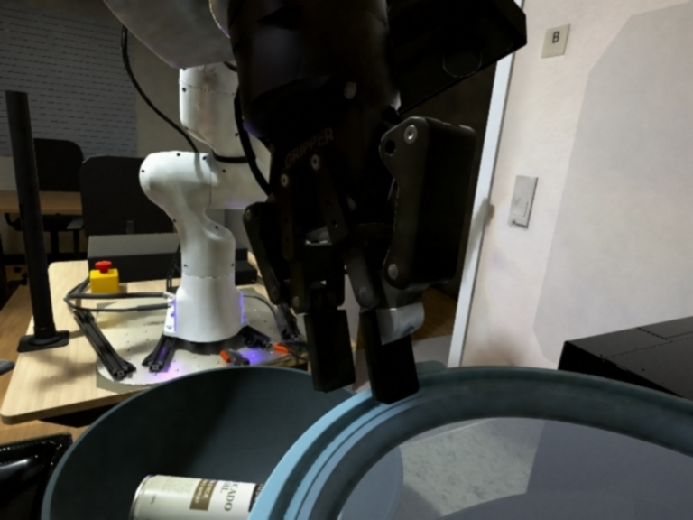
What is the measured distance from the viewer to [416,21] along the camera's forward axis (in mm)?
202

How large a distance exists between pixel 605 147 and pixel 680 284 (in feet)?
0.911

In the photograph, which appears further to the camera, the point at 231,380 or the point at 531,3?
the point at 531,3

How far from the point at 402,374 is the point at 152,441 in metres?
0.395

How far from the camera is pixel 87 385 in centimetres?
76.2

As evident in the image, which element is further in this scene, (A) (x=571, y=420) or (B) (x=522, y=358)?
(B) (x=522, y=358)

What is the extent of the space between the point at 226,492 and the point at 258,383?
0.145m

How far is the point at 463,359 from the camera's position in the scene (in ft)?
3.766

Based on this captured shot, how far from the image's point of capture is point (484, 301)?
106.7 cm

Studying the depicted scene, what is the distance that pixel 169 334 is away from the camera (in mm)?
886

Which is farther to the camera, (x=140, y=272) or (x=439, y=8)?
(x=140, y=272)

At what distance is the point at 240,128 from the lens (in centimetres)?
28.1

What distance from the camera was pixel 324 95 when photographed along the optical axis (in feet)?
0.542

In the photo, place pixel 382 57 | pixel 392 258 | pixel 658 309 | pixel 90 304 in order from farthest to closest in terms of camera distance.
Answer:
pixel 90 304, pixel 658 309, pixel 382 57, pixel 392 258

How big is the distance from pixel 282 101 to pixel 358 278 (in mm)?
77

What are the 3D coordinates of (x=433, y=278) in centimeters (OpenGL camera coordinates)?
(3.2, -0.7, -14.9)

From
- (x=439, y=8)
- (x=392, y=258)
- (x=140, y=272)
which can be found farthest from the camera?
(x=140, y=272)

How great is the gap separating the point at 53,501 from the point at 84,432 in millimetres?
73

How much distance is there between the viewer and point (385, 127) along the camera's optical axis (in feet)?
0.511

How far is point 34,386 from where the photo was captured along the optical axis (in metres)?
0.747

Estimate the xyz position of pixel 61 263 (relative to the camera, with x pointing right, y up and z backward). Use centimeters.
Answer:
(-97.4, -1.1, -140.3)

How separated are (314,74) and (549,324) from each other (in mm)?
894

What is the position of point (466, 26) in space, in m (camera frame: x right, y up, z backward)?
(0.059, 0.115, -0.202)
